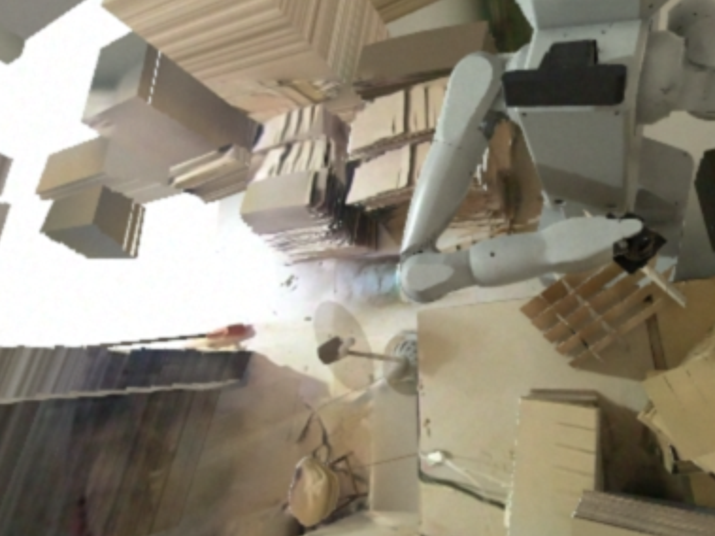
the standing fan seen at 331,325 distance from lens:
1.5 m
point 483,221 depth value:
2.0 m
closer to viewer point 695,408 vs point 282,242:
Point 695,408
which nearer point 421,299 or point 434,91:
Point 421,299
measured depth of point 529,527:
1.1 m
viewer distance to point 449,287:
0.9 m
distance from point 449,287 to point 529,527:
0.7 m
